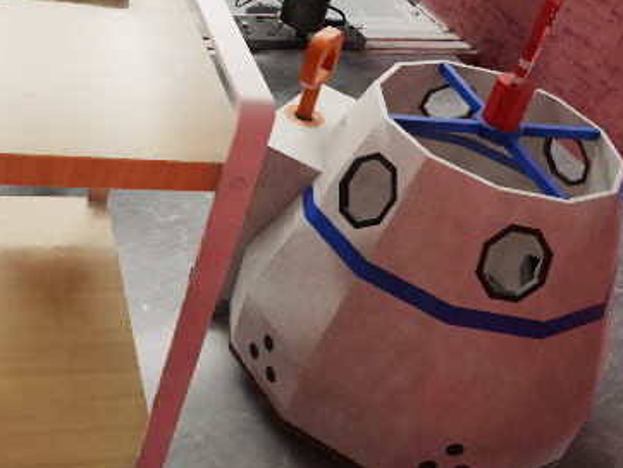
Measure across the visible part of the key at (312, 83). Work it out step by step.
True size ≈ 7.6 cm
Edge pixels: (300, 120), (331, 27)
Size in pixels = √((331 - 300)² + (120 - 27)²) = 98 px
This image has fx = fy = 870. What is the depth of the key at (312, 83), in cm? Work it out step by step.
Depth = focal length · true size / size in pixels = 870 · 7.6 / 98 = 67.5 cm
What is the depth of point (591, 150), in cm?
65.4
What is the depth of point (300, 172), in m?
0.624
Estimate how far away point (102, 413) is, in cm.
40.8
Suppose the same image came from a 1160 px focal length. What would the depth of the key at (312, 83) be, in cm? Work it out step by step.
Depth = focal length · true size / size in pixels = 1160 · 7.6 / 98 = 90.0 cm
